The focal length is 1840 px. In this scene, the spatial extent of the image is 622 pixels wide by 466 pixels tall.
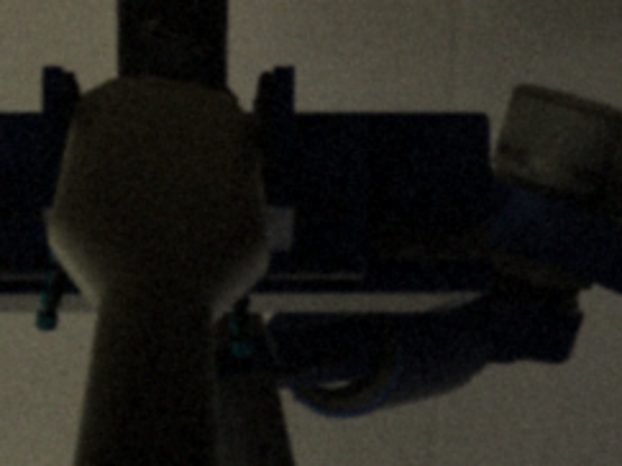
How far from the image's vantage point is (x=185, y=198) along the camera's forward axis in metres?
0.290

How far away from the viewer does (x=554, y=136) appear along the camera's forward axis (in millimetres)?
848

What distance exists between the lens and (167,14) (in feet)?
1.413

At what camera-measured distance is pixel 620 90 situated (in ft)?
3.410

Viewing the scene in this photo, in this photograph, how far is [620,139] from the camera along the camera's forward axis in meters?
0.850

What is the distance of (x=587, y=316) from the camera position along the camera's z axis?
3.607 feet

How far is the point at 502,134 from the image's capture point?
2.860ft
